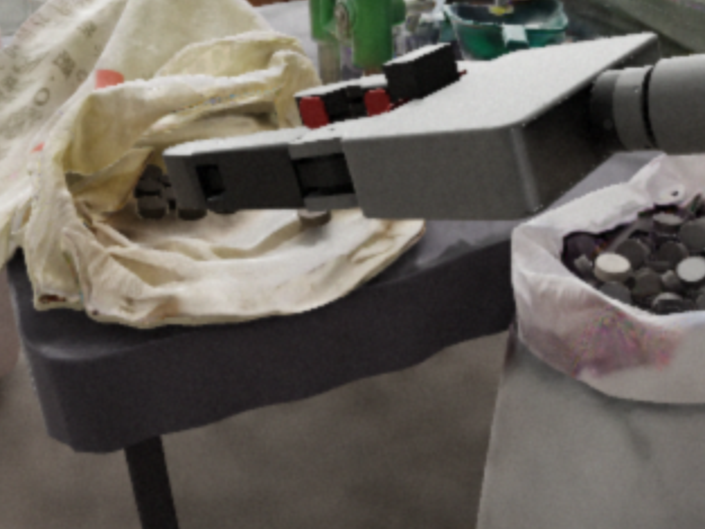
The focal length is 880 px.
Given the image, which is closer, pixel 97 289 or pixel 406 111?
pixel 406 111

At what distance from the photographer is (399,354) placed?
85.8 centimetres

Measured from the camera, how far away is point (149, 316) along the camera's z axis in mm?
723

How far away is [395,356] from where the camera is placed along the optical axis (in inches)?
33.75

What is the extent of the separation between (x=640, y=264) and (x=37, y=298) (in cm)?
58.4

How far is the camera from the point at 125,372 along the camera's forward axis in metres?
0.734

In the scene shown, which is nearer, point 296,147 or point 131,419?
point 296,147

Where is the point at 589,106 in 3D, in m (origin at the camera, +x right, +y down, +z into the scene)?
(0.117, -0.076, 0.421)

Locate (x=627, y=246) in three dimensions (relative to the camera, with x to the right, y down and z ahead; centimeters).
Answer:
(28.2, -1.4, 88.2)

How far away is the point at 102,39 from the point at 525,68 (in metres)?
0.753

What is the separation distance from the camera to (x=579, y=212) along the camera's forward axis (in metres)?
0.876

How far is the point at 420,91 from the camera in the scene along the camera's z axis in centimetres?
48.9

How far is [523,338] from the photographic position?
84.7 centimetres

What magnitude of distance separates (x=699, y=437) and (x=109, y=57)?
2.553 ft

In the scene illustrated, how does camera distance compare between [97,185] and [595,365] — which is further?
[97,185]

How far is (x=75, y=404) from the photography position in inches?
28.55

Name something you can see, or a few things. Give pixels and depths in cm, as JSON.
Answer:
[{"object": "green hand press", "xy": [345, 16], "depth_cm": 92.9}]

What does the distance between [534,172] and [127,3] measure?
83.0cm
